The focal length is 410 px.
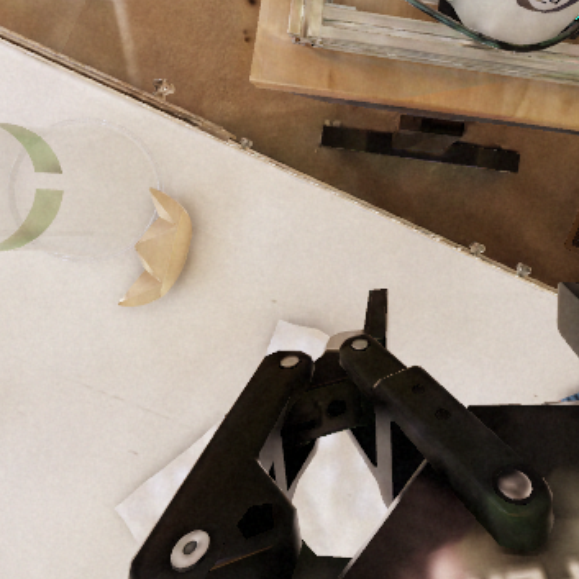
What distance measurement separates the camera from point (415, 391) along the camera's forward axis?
0.09 metres

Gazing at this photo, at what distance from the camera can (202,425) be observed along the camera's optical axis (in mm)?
329

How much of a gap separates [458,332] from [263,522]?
0.23m

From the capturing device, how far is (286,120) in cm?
129.3

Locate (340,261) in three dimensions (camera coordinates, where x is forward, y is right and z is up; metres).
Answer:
(0.284, 0.042, 0.024)

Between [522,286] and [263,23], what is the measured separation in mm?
430

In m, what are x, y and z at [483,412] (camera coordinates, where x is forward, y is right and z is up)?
(0.090, 0.045, -0.026)

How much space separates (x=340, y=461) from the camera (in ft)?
0.98

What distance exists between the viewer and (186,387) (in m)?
0.33

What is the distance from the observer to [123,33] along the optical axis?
1345mm

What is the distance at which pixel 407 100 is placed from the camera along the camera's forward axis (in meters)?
0.45

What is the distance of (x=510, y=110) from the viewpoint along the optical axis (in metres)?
0.42

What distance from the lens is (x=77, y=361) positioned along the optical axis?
337 mm

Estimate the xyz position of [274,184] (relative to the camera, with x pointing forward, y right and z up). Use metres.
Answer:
(0.283, -0.003, 0.077)
